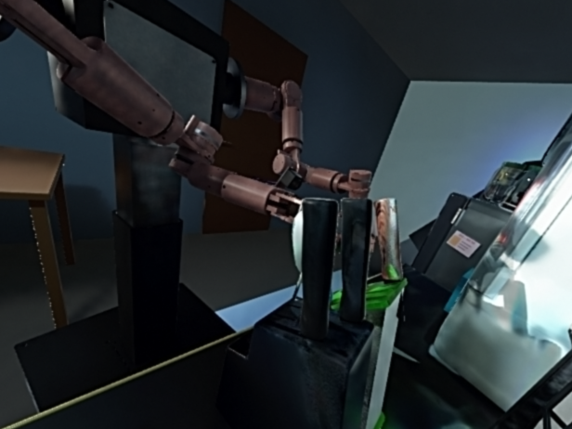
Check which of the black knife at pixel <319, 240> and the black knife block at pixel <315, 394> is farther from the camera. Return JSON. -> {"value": "black knife block"}
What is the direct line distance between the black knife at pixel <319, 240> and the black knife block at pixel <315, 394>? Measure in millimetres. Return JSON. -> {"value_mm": 125}
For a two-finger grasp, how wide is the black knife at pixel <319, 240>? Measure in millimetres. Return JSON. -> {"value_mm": 24}
